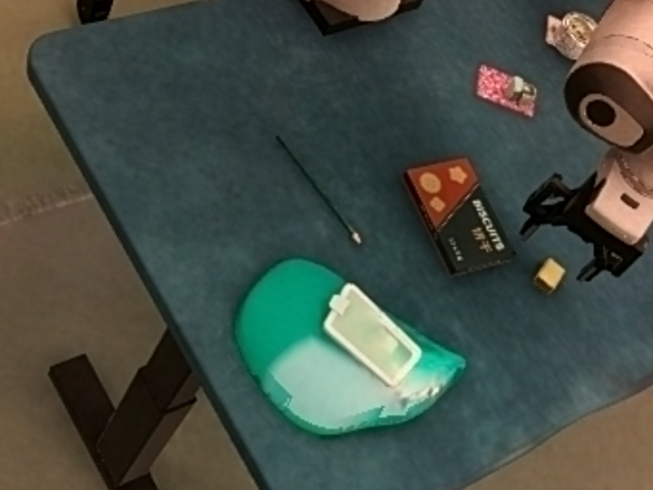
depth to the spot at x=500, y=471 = 217 centimeters.
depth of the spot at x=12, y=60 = 224 centimeters.
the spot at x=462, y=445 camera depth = 130 centimeters.
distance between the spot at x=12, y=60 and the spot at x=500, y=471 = 123 centimeters.
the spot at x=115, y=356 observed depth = 199 centimeters.
